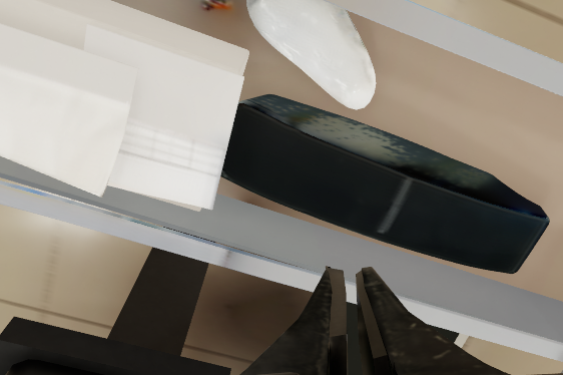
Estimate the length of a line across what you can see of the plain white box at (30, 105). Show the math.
Physical span: about 4.6 cm
Edges: (13, 161), (52, 40)
Span in the image = sqrt((52 - 13)^2 + (161 - 40)^2) = 127 px
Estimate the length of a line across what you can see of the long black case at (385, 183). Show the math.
Physical span: about 4.7 cm
Edges: (367, 236), (402, 138)
Span in the image = sqrt((402 - 367)^2 + (236 - 138)^2) = 104 px
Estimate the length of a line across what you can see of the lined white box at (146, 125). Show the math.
Physical span: about 5.6 cm
Edges: (131, 191), (165, 50)
Span in the image = sqrt((165 - 131)^2 + (191 - 50)^2) = 145 px
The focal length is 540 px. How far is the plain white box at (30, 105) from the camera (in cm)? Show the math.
Distance from the camera = focal length * physical span / span in the image = 540 * 4.6 / 127 = 19.6 cm
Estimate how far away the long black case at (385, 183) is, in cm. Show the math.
Distance from the camera = focal length * physical span / span in the image = 540 * 4.7 / 104 = 24.4 cm
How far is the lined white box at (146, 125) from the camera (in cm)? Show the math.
Distance from the camera = focal length * physical span / span in the image = 540 * 5.6 / 145 = 20.9 cm
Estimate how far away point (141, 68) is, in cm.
18.9
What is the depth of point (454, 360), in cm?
8.0
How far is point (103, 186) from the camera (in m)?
0.200
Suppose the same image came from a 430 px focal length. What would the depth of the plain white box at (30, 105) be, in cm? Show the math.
Distance from the camera = focal length * physical span / span in the image = 430 * 4.6 / 127 = 15.6 cm
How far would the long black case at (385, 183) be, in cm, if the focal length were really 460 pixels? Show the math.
Distance from the camera = focal length * physical span / span in the image = 460 * 4.7 / 104 = 20.8 cm
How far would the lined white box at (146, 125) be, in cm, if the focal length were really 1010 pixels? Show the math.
Distance from the camera = focal length * physical span / span in the image = 1010 * 5.6 / 145 = 39.0 cm
